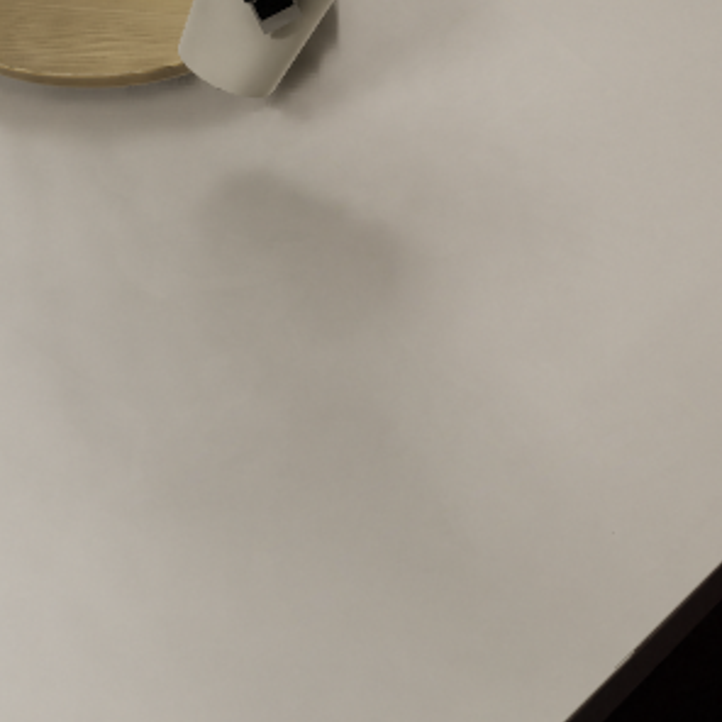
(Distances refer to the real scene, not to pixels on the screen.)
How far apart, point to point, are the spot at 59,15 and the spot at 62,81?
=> Approximately 8cm.
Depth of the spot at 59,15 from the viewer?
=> Approximately 246cm.
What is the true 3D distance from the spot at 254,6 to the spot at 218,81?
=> Approximately 6cm.
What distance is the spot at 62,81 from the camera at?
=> Approximately 239cm.
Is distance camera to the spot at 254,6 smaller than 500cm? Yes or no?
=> Yes.
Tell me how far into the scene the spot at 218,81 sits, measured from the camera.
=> Approximately 231cm.
